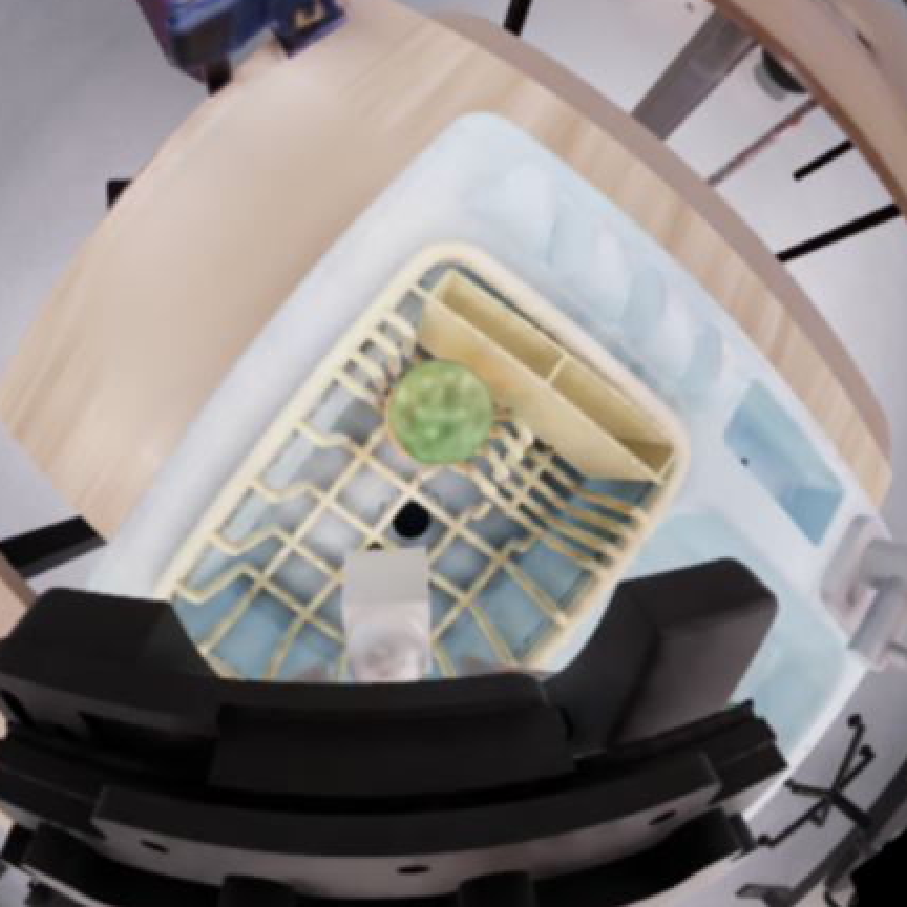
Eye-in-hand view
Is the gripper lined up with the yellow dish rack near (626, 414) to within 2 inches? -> No.
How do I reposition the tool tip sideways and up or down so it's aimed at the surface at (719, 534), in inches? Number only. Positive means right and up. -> [6, 1]
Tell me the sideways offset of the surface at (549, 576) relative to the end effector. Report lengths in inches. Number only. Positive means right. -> 3
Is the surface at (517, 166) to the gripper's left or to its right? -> right
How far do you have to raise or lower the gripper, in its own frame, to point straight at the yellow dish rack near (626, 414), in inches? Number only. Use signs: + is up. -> 3
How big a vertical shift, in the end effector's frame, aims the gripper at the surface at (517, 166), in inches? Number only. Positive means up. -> 6
